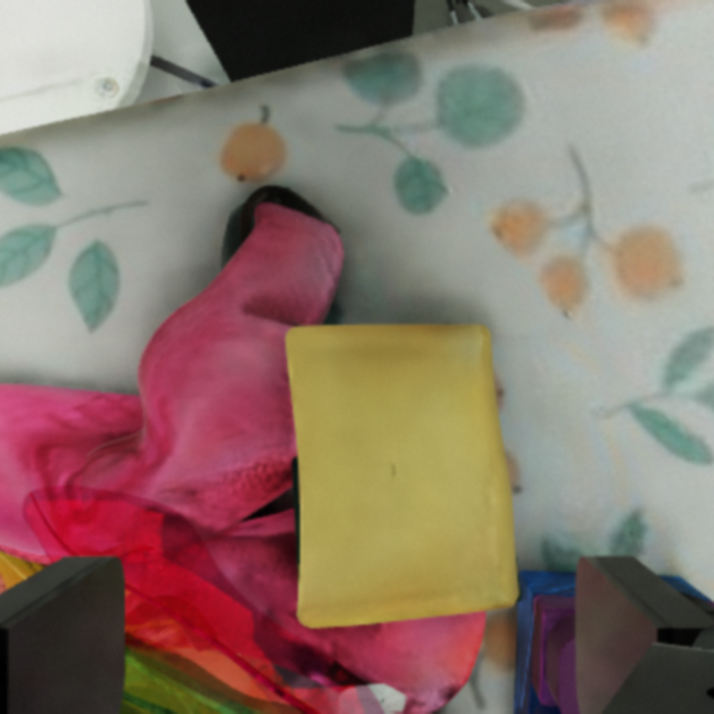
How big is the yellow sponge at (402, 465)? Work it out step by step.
Physical size ~ 9.7 cm
Edges: (397, 325), (409, 619)
Apparent size = sqrt((409 - 397)**2 + (619 - 325)**2) = 294 px
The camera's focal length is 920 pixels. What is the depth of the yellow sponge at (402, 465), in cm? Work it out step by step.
Depth = focal length * physical size / apparent size = 920 * 9.7 / 294 = 30.4 cm
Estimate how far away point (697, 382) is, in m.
0.356
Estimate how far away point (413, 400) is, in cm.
30.5
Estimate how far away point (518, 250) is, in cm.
35.6
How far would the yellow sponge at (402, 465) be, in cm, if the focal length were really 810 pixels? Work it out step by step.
Depth = focal length * physical size / apparent size = 810 * 9.7 / 294 = 26.7 cm
